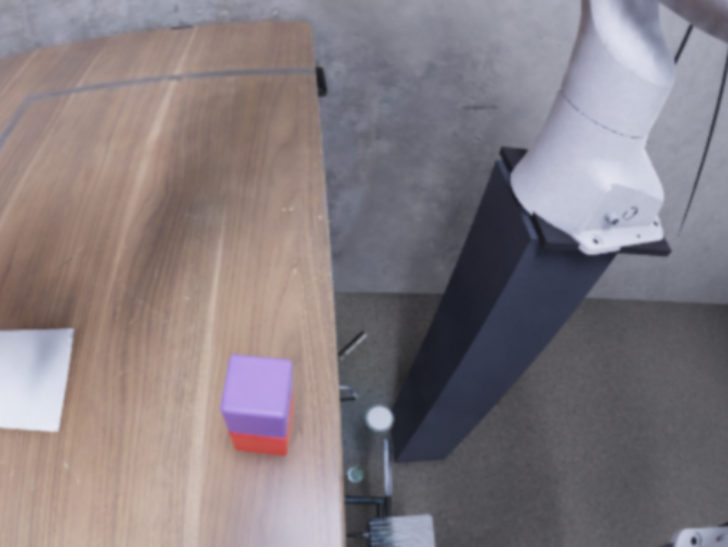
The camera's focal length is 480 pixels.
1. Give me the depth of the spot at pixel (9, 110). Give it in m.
0.612 m
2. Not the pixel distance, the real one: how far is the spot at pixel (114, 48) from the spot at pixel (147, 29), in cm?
8.9 cm
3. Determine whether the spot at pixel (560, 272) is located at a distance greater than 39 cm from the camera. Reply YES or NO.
YES
